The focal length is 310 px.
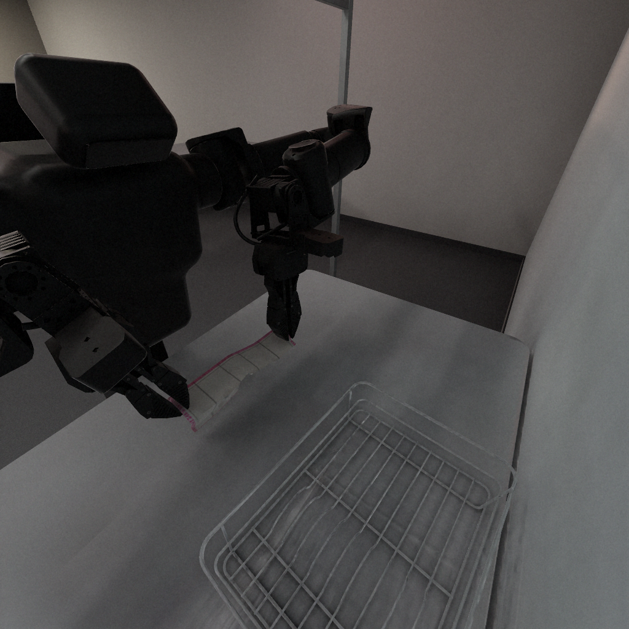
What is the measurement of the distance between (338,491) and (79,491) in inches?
18.19

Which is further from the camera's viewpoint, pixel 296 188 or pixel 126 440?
pixel 126 440

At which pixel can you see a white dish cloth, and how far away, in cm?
[227,381], 52.1 cm

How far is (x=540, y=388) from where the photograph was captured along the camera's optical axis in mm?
678

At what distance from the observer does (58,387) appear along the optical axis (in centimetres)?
168.6

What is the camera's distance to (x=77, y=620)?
42.8 cm

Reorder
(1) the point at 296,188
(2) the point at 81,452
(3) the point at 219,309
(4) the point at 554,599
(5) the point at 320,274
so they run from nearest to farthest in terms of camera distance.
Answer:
(4) the point at 554,599 → (1) the point at 296,188 → (2) the point at 81,452 → (5) the point at 320,274 → (3) the point at 219,309

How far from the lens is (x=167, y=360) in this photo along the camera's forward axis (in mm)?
828

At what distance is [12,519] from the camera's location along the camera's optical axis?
1.719ft

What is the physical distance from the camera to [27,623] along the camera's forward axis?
1.391 feet

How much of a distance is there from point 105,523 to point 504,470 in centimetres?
71.5

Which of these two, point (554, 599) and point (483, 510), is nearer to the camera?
point (554, 599)

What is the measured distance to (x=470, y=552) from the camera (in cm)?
49.6

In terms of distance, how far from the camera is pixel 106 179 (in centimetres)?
43.8

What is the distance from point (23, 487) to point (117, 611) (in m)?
0.300

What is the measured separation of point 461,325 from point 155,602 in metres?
0.929

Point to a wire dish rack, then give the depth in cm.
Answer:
(210, 578), 39.0 cm

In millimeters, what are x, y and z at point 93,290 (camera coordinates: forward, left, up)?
(481, 338, 36)

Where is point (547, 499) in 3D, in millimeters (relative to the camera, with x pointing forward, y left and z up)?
(426, -316, -250)
